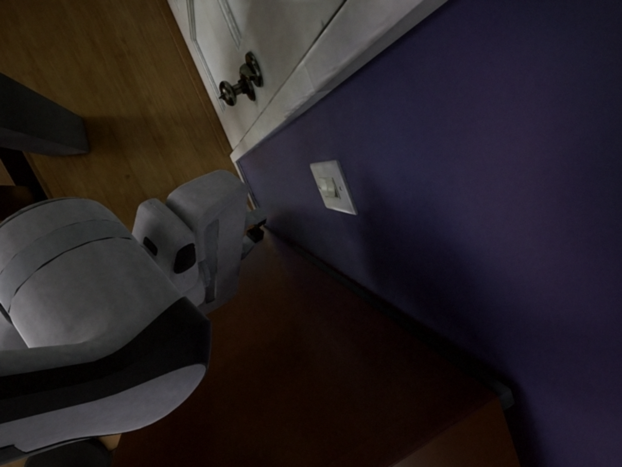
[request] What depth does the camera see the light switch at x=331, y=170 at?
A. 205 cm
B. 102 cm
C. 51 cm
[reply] C
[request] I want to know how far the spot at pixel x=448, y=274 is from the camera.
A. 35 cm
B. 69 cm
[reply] A
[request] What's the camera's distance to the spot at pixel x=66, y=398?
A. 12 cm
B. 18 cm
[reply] B
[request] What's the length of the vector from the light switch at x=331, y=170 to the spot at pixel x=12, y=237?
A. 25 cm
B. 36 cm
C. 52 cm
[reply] B
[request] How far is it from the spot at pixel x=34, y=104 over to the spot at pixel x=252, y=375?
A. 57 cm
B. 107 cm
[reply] B
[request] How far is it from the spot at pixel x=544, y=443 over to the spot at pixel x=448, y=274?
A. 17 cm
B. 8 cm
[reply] A
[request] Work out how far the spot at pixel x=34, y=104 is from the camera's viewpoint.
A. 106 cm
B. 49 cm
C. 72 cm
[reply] A
